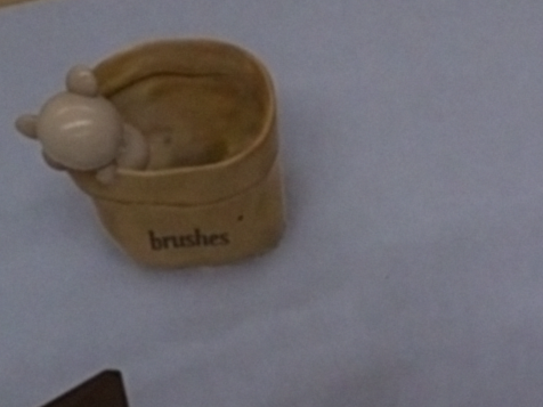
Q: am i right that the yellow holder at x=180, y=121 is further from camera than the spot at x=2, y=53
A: No
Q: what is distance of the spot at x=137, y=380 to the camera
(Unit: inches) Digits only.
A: 9.4
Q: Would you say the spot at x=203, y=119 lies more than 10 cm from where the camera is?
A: Yes
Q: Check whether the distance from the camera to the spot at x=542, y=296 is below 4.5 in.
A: No
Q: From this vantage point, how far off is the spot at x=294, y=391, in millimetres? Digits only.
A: 229
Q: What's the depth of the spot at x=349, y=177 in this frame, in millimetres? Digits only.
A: 283
